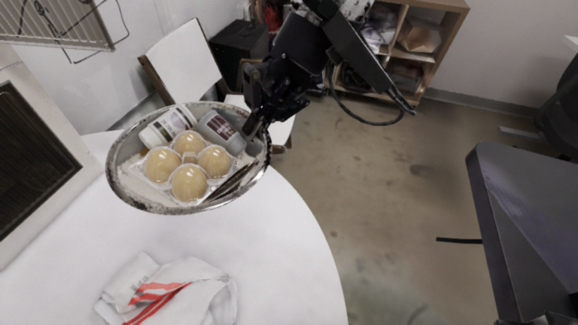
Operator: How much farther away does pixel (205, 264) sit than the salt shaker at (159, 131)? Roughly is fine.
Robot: ~9 centimetres
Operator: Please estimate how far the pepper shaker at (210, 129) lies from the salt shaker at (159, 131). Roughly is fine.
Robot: ~6 centimetres
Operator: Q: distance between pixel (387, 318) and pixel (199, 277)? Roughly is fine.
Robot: ~101 centimetres
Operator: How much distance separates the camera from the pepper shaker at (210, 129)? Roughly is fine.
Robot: ~35 centimetres
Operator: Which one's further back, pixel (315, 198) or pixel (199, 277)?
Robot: pixel (315, 198)
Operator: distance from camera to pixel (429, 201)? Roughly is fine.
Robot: ~151 centimetres
